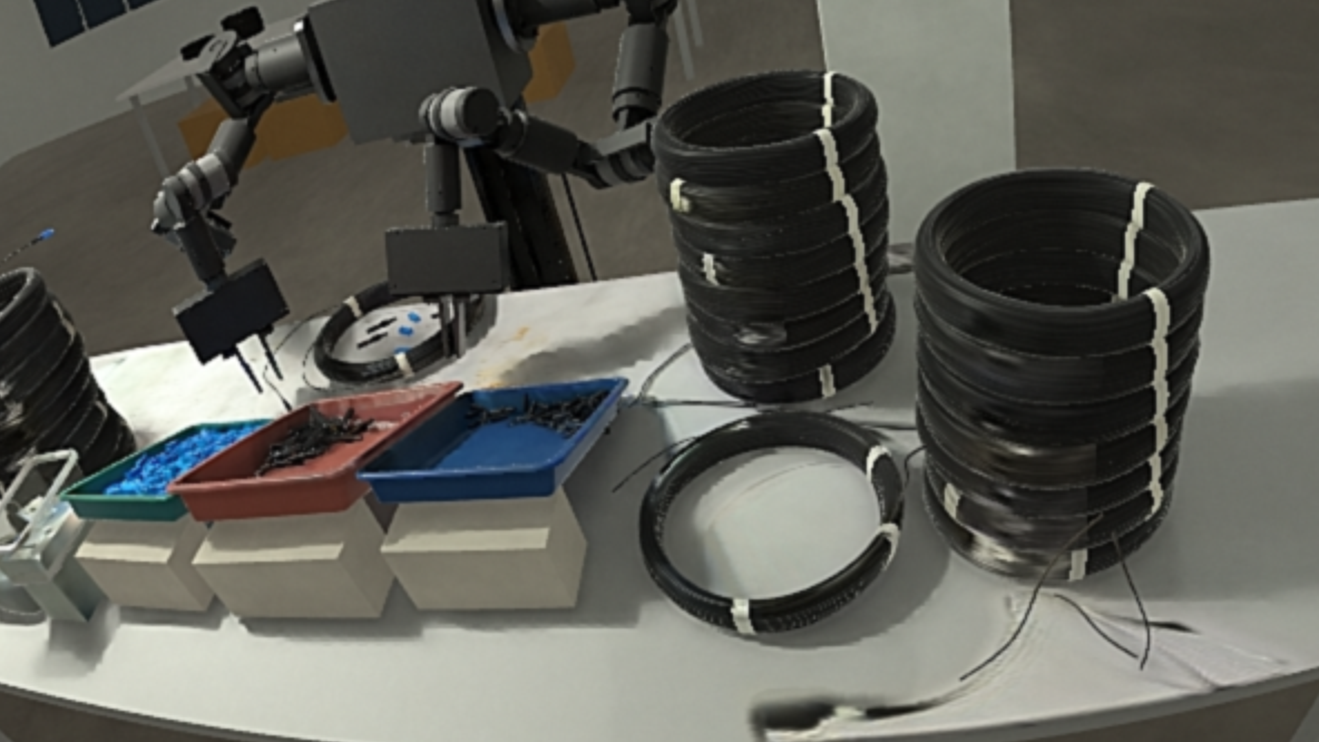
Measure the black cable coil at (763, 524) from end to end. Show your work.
Real size ≈ 26.4 cm
Endpoints: (650, 573), (897, 467)
Size in pixels = sqrt((897 - 650)^2 + (573 - 467)^2) = 269 px
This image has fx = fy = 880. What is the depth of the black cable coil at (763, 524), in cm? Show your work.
Distance from the camera = focal length * real size / size in pixels = 880 * 26.4 / 269 = 86.4 cm
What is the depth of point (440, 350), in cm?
121.2
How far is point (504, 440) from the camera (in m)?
0.99
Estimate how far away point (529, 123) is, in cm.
108.3
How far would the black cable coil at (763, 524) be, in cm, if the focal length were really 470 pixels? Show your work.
Distance from the camera = focal length * real size / size in pixels = 470 * 26.4 / 269 = 46.1 cm
